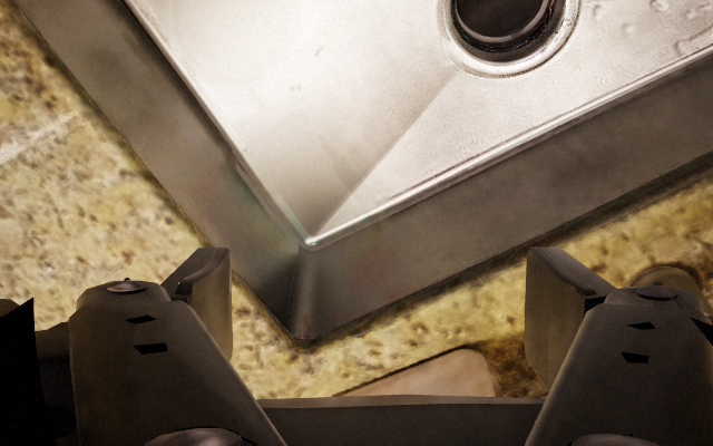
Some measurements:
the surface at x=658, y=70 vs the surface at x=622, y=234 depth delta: 0.093 metres
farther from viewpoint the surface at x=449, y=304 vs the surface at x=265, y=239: the surface at x=265, y=239
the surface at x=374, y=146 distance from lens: 0.635 metres
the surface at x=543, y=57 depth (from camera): 0.596 metres
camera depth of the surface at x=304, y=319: 0.602 metres
